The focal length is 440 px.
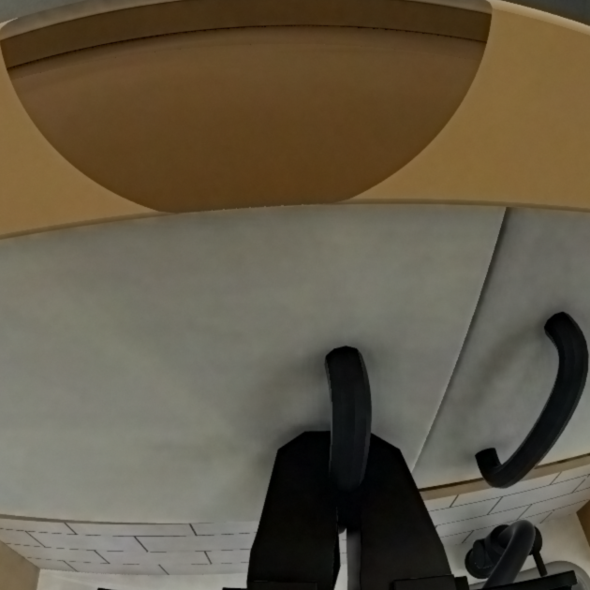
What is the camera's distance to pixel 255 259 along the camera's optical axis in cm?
6.7

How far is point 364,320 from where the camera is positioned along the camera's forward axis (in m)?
0.077

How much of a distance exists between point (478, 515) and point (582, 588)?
6.99 inches

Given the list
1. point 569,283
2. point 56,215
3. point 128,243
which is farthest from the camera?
point 569,283

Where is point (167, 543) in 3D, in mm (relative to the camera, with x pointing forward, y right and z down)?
(299, -101, 193)

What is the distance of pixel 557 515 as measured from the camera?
15.06 inches

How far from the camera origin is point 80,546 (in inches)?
11.81

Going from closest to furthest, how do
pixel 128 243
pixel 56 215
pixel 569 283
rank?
pixel 56 215, pixel 128 243, pixel 569 283

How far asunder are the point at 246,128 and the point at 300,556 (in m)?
0.071

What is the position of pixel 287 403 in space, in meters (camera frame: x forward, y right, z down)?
(0.090, -0.002, 0.022)

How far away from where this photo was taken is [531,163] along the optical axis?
0.055ft

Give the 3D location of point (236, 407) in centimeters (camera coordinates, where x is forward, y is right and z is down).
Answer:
(9.0, -1.2, 2.3)

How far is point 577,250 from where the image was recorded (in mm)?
79

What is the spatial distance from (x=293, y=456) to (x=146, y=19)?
11.6cm

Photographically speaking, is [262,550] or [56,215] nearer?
[56,215]

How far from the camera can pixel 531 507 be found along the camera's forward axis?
0.344 m

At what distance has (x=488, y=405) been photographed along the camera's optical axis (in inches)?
4.29

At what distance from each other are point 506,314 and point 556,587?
6.0 centimetres

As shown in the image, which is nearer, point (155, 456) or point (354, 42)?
point (354, 42)

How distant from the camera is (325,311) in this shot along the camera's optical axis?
7.5cm

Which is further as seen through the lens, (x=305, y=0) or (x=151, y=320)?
(x=305, y=0)

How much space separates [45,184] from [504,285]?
0.085 m
